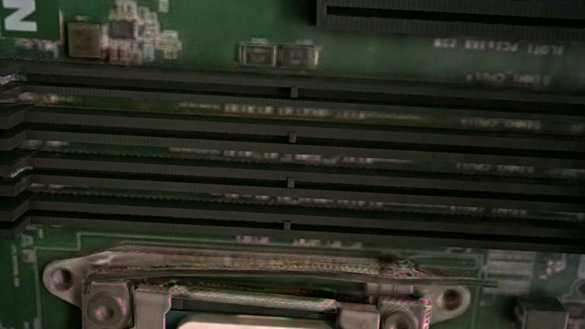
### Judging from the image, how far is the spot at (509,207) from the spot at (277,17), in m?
0.066

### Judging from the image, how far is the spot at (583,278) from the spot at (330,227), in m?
0.063

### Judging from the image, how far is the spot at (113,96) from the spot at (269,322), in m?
0.063

